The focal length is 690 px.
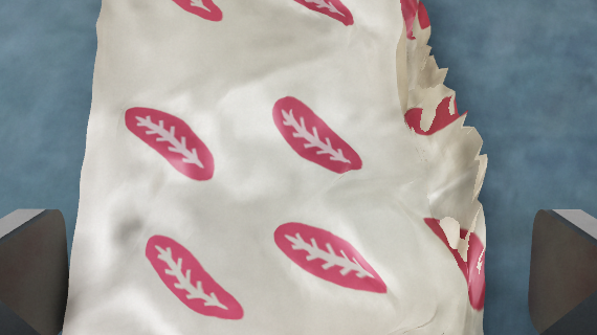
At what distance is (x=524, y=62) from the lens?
0.601 ft

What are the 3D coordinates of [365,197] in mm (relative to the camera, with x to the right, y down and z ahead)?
(14, 6, 142)

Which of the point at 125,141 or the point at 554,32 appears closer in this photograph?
the point at 125,141

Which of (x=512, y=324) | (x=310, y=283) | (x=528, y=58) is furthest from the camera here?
(x=528, y=58)

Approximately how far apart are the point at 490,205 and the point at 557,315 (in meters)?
0.055

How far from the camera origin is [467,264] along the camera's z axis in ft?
0.447

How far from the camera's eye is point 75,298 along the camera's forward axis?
4.93 inches

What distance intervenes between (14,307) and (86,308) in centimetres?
2.0

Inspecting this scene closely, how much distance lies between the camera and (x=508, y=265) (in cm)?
16.0

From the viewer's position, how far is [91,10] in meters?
0.193

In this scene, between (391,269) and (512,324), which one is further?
(512,324)

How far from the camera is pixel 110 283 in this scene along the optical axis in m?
0.125

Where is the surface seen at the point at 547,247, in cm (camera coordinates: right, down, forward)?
(4.3, 1.4, 11.8)

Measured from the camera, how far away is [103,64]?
148 millimetres

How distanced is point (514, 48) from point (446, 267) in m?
0.077

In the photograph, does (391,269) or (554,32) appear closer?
(391,269)

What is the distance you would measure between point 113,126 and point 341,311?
0.193ft

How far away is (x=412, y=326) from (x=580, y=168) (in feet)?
0.233

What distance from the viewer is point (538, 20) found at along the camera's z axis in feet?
0.619

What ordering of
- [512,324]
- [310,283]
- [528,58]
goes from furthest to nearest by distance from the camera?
1. [528,58]
2. [512,324]
3. [310,283]

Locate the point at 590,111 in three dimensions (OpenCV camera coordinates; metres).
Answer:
(0.074, -0.014, 0.176)

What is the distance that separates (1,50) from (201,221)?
9.2 centimetres

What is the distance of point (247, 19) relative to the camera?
0.520 feet
